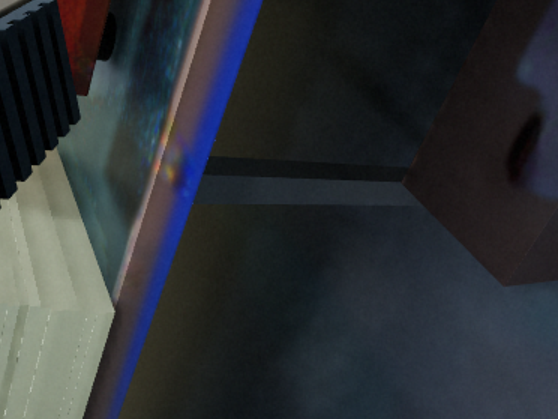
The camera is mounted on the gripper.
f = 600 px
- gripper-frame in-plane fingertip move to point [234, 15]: Left: 3.4 cm and down: 2.9 cm
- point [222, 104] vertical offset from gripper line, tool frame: Down: 6.5 cm
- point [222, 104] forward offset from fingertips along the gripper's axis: 11.5 cm
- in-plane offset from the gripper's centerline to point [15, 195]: Left: 15.3 cm and down: 13.0 cm
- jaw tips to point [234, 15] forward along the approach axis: 11.3 cm
